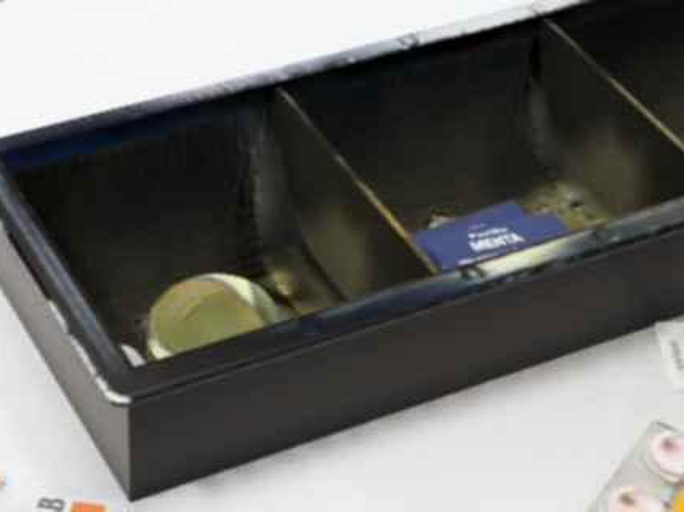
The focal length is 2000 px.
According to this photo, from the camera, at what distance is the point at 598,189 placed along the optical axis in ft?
1.49

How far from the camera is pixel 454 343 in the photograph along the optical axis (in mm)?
397

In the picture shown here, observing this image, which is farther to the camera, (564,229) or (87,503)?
(564,229)

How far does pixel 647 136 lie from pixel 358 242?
70 millimetres

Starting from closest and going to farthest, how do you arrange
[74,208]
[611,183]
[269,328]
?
[269,328] < [74,208] < [611,183]

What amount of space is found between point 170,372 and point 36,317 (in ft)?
0.18

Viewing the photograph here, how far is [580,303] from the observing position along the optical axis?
1.342ft

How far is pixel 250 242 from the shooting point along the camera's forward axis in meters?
0.43

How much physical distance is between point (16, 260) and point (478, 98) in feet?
0.38

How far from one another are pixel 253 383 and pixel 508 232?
0.09 metres

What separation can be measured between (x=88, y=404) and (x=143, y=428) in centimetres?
2.2

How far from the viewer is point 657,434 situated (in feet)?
1.31

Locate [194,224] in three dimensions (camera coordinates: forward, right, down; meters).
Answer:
(0.429, -0.032, -0.007)

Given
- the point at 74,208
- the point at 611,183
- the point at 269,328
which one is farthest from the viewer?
the point at 611,183

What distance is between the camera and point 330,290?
1.399 ft

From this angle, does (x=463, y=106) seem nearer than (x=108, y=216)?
No

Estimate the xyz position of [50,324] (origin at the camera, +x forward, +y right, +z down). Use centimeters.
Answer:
(39.5, -5.8, 1.3)

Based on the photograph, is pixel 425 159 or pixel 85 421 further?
pixel 425 159

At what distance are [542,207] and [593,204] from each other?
0.01 m

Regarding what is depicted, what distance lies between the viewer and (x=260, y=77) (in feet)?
1.42

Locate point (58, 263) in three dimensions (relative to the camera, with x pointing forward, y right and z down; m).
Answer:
(0.380, -0.054, 0.001)

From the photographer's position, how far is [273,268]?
0.43 metres

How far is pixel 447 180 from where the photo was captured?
453 mm
